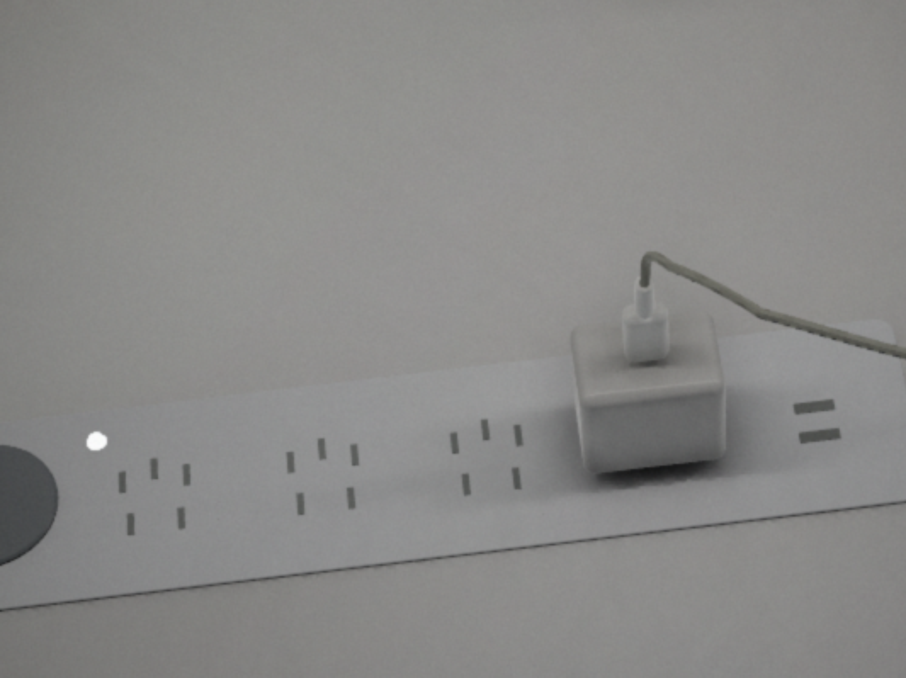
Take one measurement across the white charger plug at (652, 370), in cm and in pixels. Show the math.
Real size ≈ 3.6 cm
Edges: (572, 380), (720, 363)
Size in pixels = √((720 - 572)² + (380 - 363)²) = 149 px
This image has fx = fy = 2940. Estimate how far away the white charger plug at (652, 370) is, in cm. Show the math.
Distance = focal length × real size / size in pixels = 2940 × 3.6 / 149 = 71.0 cm
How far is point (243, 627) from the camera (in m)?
0.722
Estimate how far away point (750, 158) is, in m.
0.801
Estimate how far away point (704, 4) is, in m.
0.836
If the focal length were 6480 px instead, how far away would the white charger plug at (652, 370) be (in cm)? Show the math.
Distance = focal length × real size / size in pixels = 6480 × 3.6 / 149 = 156.6 cm
